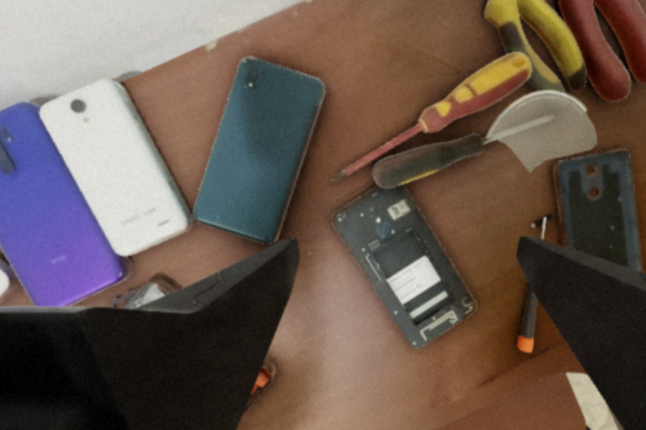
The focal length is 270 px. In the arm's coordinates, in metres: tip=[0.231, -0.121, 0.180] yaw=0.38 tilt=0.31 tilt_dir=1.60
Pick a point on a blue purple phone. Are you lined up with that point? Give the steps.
Blue purple phone: at (12, 180)
Going straight down, the gripper lands at: (374, 215)
Offset right in the image: about -0.284 m
Offset up in the image: about 0.037 m
Image right, in the arm's axes = (cos(yaw), sin(yaw)) = (cos(0.38), sin(0.38)) = (0.929, 0.371)
Image up, in the arm's axes = (-sin(yaw), cos(yaw)) = (-0.371, 0.929)
Move = offset right * image right + offset up * image up = -0.284 * (0.929, 0.371) + 0.037 * (-0.371, 0.929) = (-0.278, -0.071) m
Goal = tip + move = (0.231, -0.121) + (-0.278, -0.071) = (-0.047, -0.192) m
Distance to move = sqrt((-0.278)^2 + (-0.071)^2) = 0.287 m
Lined up (within 0.02 m)? 0.287 >= 0.02, so no
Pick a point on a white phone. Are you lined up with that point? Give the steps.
White phone: at (114, 178)
Going straight down, the gripper lands at: (374, 215)
Offset right in the image: about -0.207 m
Offset up in the image: about 0.036 m
Image right, in the arm's axes = (cos(yaw), sin(yaw)) = (cos(0.38), sin(0.38)) = (0.929, 0.371)
Image up, in the arm's axes = (-sin(yaw), cos(yaw)) = (-0.371, 0.929)
Move = offset right * image right + offset up * image up = -0.207 * (0.929, 0.371) + 0.036 * (-0.371, 0.929) = (-0.206, -0.043) m
Goal = tip + move = (0.231, -0.121) + (-0.206, -0.043) = (0.025, -0.164) m
Distance to move = sqrt((-0.206)^2 + (-0.043)^2) = 0.210 m
Lined up (within 0.02 m)? 0.210 >= 0.02, so no
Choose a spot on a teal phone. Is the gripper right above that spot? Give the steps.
Teal phone: at (270, 159)
Going straight down, the gripper lands at: (374, 215)
Offset right in the image: about -0.085 m
Offset up in the image: about 0.049 m
Image right, in the arm's axes = (cos(yaw), sin(yaw)) = (cos(0.38), sin(0.38)) = (0.929, 0.371)
Image up, in the arm's axes = (-sin(yaw), cos(yaw)) = (-0.371, 0.929)
Move = offset right * image right + offset up * image up = -0.085 * (0.929, 0.371) + 0.049 * (-0.371, 0.929) = (-0.097, 0.014) m
Goal = tip + move = (0.231, -0.121) + (-0.097, 0.014) = (0.134, -0.107) m
Distance to move = sqrt((-0.097)^2 + 0.014^2) = 0.098 m
Lined up (within 0.02 m)? 0.098 >= 0.02, so no
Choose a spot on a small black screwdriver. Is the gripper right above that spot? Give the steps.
Small black screwdriver: at (530, 307)
Going straight down, the gripper lands at: (374, 215)
Offset right in the image: about 0.138 m
Offset up in the image: about -0.086 m
Image right, in the arm's axes = (cos(yaw), sin(yaw)) = (cos(0.38), sin(0.38)) = (0.929, 0.371)
Image up, in the arm's axes = (-sin(yaw), cos(yaw)) = (-0.371, 0.929)
Move = offset right * image right + offset up * image up = 0.138 * (0.929, 0.371) + (-0.086) * (-0.371, 0.929) = (0.160, -0.029) m
Goal = tip + move = (0.231, -0.121) + (0.160, -0.029) = (0.391, -0.150) m
Distance to move = sqrt(0.160^2 + (-0.029)^2) = 0.163 m
Lined up (within 0.02 m)? 0.163 >= 0.02, so no
